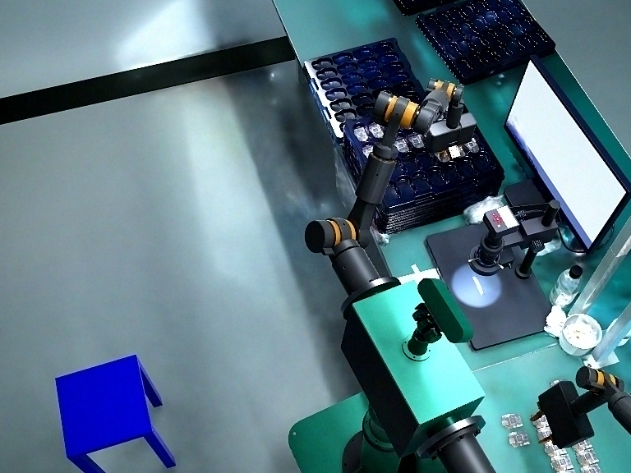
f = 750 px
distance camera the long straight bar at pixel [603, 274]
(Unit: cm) approx. 199 cm
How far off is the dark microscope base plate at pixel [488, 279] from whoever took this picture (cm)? approx. 231 cm
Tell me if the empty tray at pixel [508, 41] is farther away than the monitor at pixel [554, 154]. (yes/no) yes
